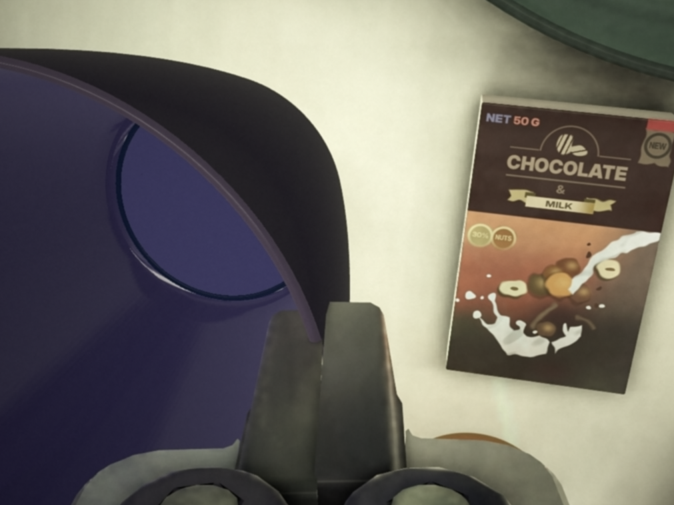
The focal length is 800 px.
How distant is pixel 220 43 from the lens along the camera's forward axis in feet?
0.716

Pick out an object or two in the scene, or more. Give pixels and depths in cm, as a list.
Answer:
- small brown food box (572,215): 20.1 cm

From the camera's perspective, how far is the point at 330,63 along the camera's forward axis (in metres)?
0.215

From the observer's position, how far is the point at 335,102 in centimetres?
21.8

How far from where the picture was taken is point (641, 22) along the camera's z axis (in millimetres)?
180

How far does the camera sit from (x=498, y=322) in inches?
8.40

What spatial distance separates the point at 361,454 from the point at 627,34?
0.472 feet

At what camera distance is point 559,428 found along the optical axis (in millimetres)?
240

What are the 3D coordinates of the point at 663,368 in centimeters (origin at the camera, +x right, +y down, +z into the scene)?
(9.4, 3.3, 22.8)

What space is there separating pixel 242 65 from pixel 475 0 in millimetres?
65

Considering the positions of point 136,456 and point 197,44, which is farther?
point 197,44

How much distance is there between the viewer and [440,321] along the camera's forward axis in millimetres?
235

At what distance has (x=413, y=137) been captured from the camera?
218 millimetres

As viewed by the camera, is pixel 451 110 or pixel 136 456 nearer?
pixel 136 456

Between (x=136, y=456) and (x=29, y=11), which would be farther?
(x=29, y=11)

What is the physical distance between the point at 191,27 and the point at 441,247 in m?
0.092

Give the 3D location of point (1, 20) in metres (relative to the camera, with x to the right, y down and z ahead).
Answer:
(-0.095, -0.066, 0.226)

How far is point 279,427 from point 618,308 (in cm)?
16.2
